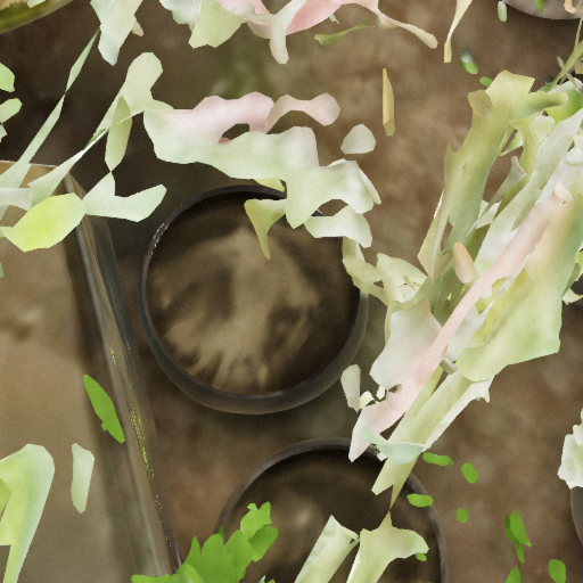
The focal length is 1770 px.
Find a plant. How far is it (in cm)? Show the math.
Pixel: (519, 295)
Edge pixels: (126, 76), (533, 358)
Span in pixels = √((533 − 126)² + (358 − 76)²) = 495 px
Physical span ≈ 11.4 cm
Distance from the camera = focal length × physical span ÷ span in pixels = 1770 × 11.4 ÷ 495 = 40.8 cm
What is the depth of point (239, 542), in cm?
64.9
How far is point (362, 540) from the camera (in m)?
0.385
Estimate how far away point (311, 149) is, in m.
0.415
